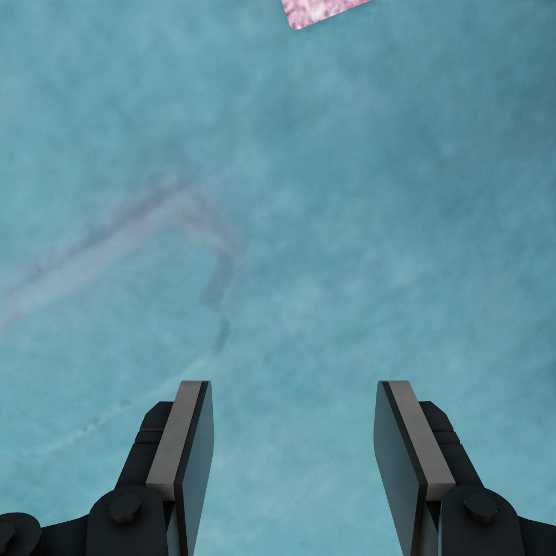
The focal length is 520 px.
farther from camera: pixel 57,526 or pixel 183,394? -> pixel 183,394
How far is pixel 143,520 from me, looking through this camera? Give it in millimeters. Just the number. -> 84
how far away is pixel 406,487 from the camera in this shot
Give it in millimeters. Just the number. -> 102
